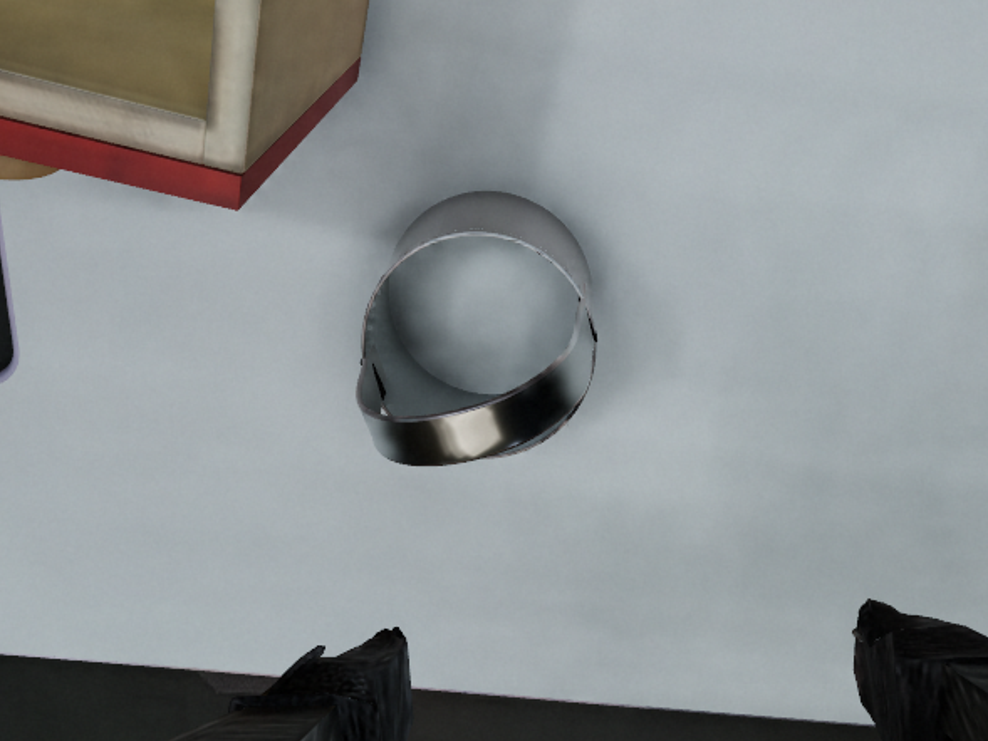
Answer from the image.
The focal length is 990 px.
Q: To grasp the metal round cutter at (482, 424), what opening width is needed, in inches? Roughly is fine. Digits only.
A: 2
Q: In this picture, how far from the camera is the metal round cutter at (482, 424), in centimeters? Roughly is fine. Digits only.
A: 19
